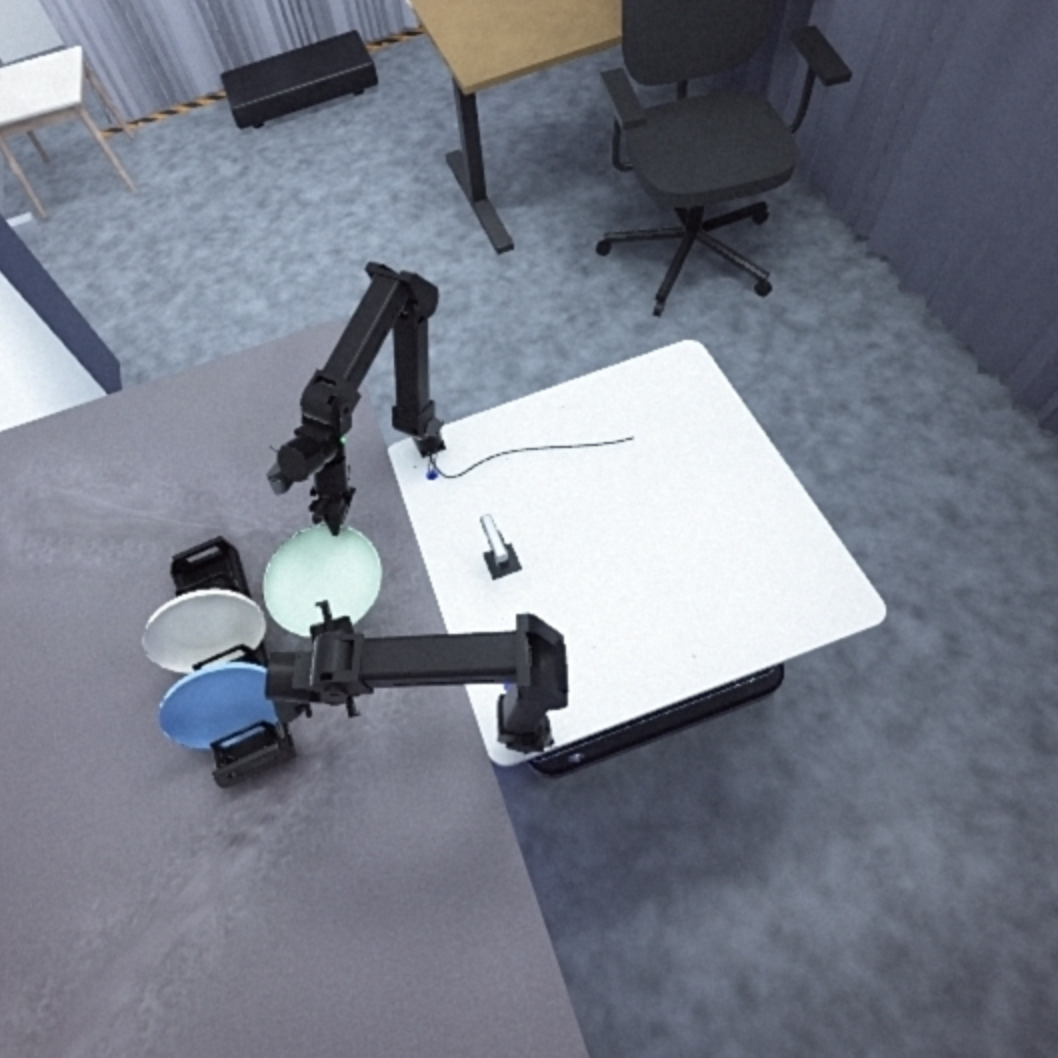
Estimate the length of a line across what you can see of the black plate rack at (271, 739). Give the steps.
Real size ~ 13.2 cm
Edge pixels: (216, 766), (289, 733)
Size in pixels = sqrt((289 - 216)**2 + (766 - 733)**2) = 80 px
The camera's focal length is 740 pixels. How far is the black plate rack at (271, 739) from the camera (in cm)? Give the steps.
Distance from the camera = focal length * real size / size in pixels = 740 * 13.2 / 80 = 122.1 cm
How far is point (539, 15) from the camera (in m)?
2.37
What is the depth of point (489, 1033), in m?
1.03
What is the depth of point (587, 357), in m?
2.57
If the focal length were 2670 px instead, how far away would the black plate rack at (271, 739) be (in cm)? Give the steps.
Distance from the camera = focal length * real size / size in pixels = 2670 * 13.2 / 80 = 440.6 cm
